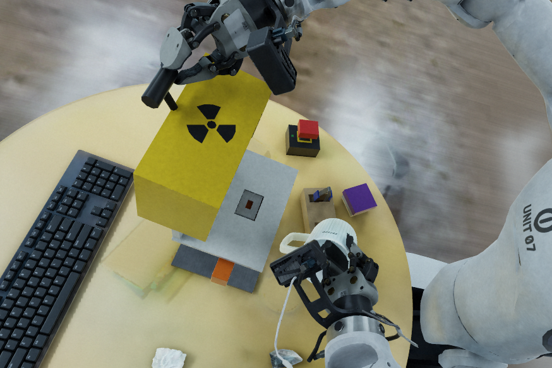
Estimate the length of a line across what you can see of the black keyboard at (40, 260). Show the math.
Physical size ≈ 12.9 cm
Endpoints: (18, 249), (82, 281)
Size in pixels = √((82 − 18)² + (281 − 249)²) = 72 px
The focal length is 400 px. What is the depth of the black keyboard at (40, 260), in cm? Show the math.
Distance from the camera = focal length × physical size ÷ size in pixels = 400 × 12.9 ÷ 72 = 71.7 cm
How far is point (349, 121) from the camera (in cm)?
209.0
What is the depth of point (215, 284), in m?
0.85
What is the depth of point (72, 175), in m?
0.83
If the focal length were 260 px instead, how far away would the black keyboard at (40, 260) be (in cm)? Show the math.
Distance from the camera = focal length × physical size ÷ size in pixels = 260 × 12.9 ÷ 72 = 46.6 cm
